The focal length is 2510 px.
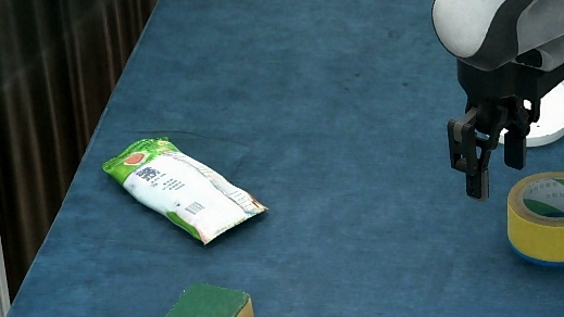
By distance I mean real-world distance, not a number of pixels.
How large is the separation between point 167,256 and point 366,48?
473 mm

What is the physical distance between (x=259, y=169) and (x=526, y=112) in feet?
1.412

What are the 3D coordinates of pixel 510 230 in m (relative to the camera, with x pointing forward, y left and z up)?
(2.658, -0.243, -0.077)

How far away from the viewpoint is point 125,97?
9.777 feet

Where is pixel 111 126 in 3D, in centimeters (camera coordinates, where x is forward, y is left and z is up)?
(292.8, 19.9, 3.7)

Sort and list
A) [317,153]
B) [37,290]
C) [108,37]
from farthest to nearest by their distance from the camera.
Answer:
[108,37], [317,153], [37,290]

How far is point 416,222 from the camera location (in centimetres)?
273.0

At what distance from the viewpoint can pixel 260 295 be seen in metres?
2.635

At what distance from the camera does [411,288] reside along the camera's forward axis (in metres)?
2.630

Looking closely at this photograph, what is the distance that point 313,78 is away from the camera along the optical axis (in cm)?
299.1

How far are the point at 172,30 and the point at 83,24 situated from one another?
18.8 centimetres

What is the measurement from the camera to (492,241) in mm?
2692

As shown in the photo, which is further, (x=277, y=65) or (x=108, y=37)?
(x=108, y=37)

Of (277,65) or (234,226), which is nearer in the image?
(234,226)

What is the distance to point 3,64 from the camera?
10.404ft

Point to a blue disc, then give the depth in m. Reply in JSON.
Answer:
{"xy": [528, 258], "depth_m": 2.649}

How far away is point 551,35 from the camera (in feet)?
7.517

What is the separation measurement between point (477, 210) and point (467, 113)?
12.26 inches
